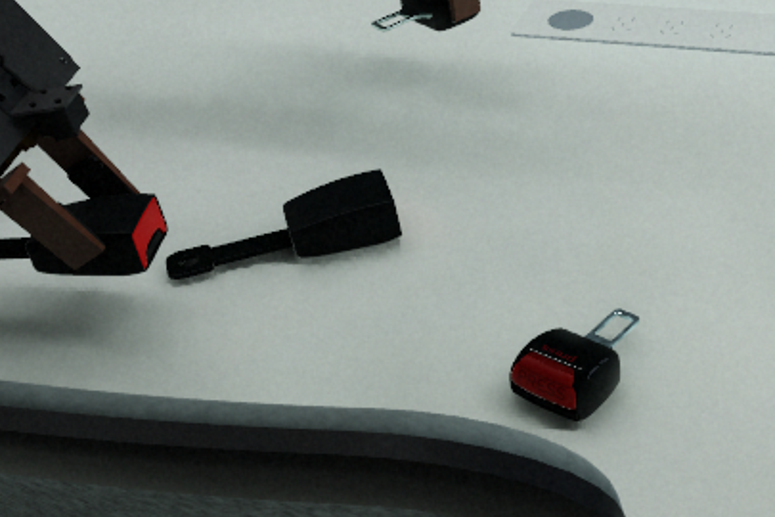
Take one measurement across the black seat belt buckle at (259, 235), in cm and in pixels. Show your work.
Actual size ~ 16.0 cm
Endpoints: (166, 259), (394, 202)
Size in pixels = sqrt((394 - 166)**2 + (259 - 202)**2) = 235 px
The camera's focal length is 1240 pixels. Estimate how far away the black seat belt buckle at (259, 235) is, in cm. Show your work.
Distance from the camera = focal length * actual size / size in pixels = 1240 * 16.0 / 235 = 84.4 cm
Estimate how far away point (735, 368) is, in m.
0.72
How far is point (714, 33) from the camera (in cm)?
105.2
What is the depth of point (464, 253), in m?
0.83
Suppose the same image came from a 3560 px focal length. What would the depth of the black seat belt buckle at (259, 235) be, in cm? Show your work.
Distance from the camera = focal length * actual size / size in pixels = 3560 * 16.0 / 235 = 242.4 cm
